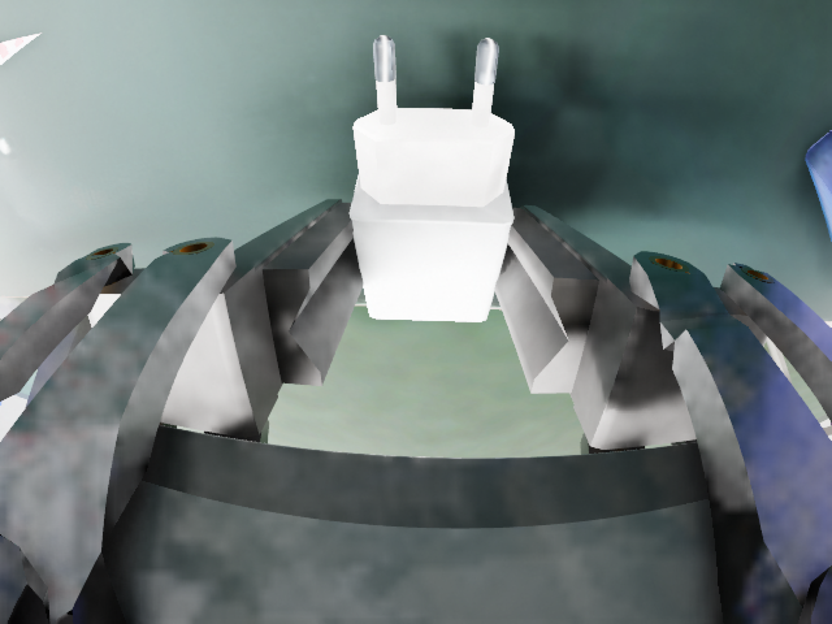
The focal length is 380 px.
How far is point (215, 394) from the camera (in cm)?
4.9
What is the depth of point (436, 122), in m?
0.073
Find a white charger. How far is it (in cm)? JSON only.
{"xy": [412, 233], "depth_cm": 8.6}
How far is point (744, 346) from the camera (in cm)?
2.4
